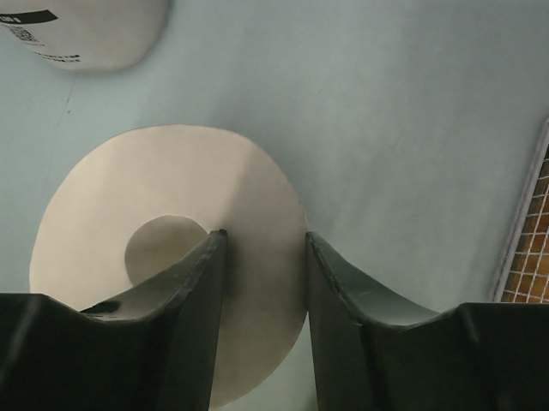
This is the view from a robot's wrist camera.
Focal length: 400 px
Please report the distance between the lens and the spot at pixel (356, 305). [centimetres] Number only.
8.1
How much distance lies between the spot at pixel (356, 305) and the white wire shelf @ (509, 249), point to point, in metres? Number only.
0.235
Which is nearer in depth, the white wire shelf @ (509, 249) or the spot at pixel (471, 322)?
spot at pixel (471, 322)
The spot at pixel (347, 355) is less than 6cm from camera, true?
no
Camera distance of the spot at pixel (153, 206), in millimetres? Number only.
154
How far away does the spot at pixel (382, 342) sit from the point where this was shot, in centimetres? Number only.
6.1
